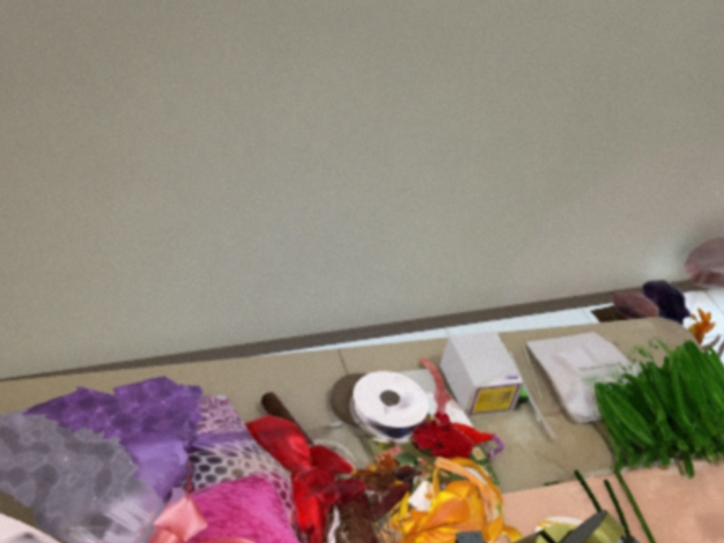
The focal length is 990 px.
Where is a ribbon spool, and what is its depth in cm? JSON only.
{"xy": [365, 390], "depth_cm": 148.7}
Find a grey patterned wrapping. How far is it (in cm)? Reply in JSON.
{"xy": [109, 464], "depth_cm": 128.9}
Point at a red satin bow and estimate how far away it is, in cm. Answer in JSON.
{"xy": [308, 483], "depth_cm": 134.9}
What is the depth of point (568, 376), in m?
1.58
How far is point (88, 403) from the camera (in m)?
1.35
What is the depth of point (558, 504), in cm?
141.9
